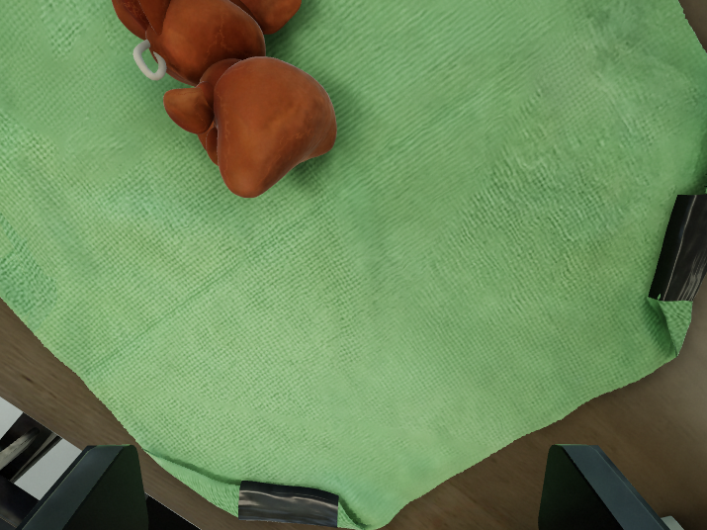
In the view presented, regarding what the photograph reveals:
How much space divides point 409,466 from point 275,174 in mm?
157

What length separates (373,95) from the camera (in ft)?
0.540

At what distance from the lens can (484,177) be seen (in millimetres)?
174

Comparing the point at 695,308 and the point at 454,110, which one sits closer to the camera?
the point at 454,110

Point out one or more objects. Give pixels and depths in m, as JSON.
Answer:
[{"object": "reddish-brown plush toy", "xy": [255, 91], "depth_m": 0.124}]

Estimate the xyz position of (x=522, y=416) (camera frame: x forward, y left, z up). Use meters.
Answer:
(0.202, -0.081, -0.073)

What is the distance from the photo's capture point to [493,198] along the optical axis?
17.6cm

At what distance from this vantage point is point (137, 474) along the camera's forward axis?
0.073 metres

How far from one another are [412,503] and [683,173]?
19.7 centimetres

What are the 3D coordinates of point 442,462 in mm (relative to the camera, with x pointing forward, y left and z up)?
(208, -44, -98)

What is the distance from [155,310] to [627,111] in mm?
217

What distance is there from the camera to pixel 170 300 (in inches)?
7.30

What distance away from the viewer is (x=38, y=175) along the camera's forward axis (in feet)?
0.561

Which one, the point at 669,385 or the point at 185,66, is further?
the point at 669,385

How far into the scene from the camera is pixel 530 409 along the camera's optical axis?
7.89 inches

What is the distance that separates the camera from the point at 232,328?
0.189 m

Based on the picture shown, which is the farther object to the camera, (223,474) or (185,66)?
(223,474)

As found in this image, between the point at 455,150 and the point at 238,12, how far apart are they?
0.095m
